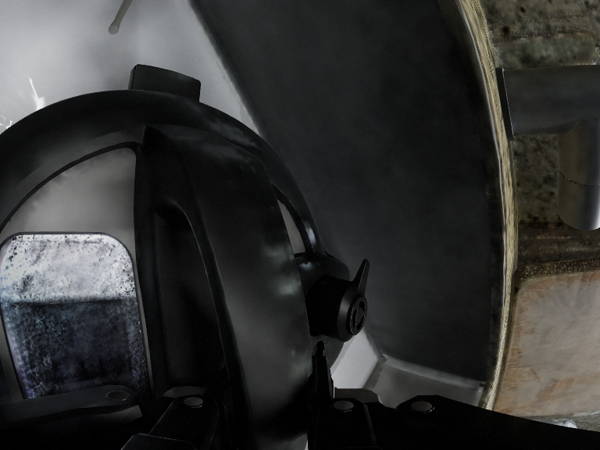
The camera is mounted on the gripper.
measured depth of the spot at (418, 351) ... 284 millimetres.
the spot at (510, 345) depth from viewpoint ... 252 millimetres.
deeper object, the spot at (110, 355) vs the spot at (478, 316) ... The spot at (478, 316).
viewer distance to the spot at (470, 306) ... 196 millimetres.
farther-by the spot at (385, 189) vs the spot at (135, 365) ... 89 millimetres.
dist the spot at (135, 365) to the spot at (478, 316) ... 224 millimetres.
